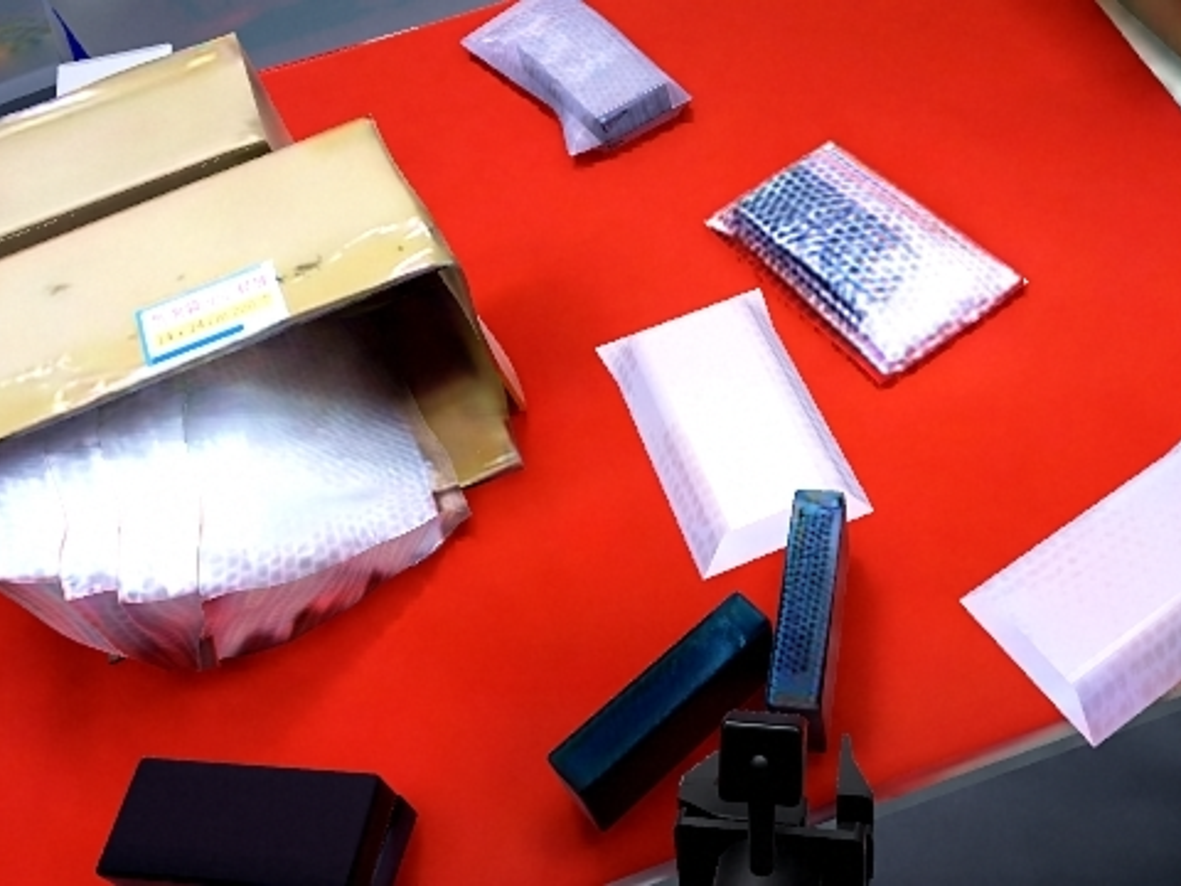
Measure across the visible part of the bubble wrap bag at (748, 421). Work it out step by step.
True span: about 12.7 cm
Endpoints: (654, 466), (809, 394)
Apparent span = sqrt((809 - 654)^2 + (466 - 394)^2) = 171 px
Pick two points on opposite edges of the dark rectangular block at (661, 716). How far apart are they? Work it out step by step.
True span: about 15.7 cm
Endpoints: (571, 798), (769, 621)
Apparent span = sqrt((769 - 571)^2 + (798 - 621)^2) = 266 px
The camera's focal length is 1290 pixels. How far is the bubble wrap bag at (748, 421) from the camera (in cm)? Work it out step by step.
Depth = focal length * true span / apparent span = 1290 * 12.7 / 171 = 95.8 cm
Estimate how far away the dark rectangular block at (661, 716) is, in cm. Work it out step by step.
Depth = focal length * true span / apparent span = 1290 * 15.7 / 266 = 76.1 cm
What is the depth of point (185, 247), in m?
0.89
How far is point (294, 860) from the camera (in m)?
0.74
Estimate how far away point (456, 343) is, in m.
1.04
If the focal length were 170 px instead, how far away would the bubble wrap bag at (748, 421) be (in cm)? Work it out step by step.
Depth = focal length * true span / apparent span = 170 * 12.7 / 171 = 12.6 cm
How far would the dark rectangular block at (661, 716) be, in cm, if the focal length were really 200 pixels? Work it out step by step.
Depth = focal length * true span / apparent span = 200 * 15.7 / 266 = 11.8 cm
